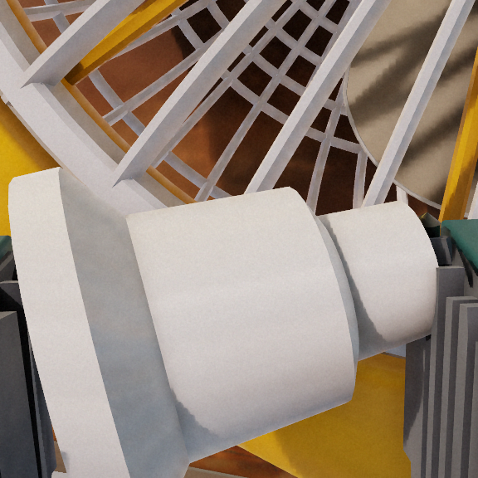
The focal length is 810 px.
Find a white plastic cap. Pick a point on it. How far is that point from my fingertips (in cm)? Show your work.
Where the fingertips would meet: pixel (233, 349), depth ≈ 7.9 cm
White plastic cap: pixel (273, 290), depth ≈ 5.9 cm
Forward = object depth - fingertip depth = 5.9 - 7.9 = -2.0 cm
Right of the fingertips ≈ 0.4 cm
Down from the fingertips ≈ -0.7 cm
Total distance = √(forward² + right² + down²) = √((-2.0)² + 0.4² + (-0.7)²) = 2.2 cm
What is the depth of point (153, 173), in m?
0.124
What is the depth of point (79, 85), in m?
0.226
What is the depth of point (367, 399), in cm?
11.8
